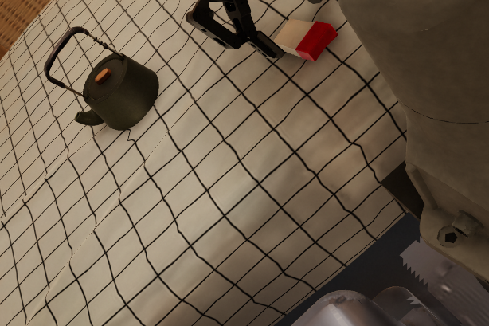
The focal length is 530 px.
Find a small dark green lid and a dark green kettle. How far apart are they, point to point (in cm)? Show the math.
Small dark green lid: at (96, 90), depth ≈ 69.0 cm
Dark green kettle: at (113, 110), depth ≈ 67.9 cm
Gap across the image ≈ 3.6 cm
Depth gap = 69.0 - 67.9 = 1.1 cm
Total distance = sqrt(gap across the image^2 + depth gap^2) = sqrt(3.6^2 + 1.1^2) = 3.8 cm
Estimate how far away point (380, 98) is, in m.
0.53
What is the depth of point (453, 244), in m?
0.37
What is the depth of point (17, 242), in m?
0.74
